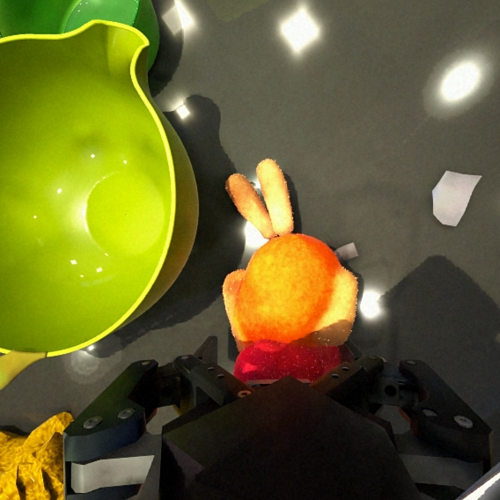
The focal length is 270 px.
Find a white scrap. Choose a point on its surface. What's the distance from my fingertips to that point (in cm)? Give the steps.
Where the fingertips would meet: at (278, 345), depth ≈ 20.0 cm
White scrap: at (456, 202), depth ≈ 21.0 cm
Forward = object depth − fingertip depth = 21.0 − 20.0 = 1.0 cm
Right of the fingertips ≈ 14.0 cm
Down from the fingertips ≈ -10.8 cm
Straight-line distance = √(forward² + right² + down²) = √(1.0² + 14.0² + (-10.8)²) = 17.7 cm
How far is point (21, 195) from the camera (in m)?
0.223
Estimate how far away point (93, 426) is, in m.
0.087
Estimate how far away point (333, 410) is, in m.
0.064
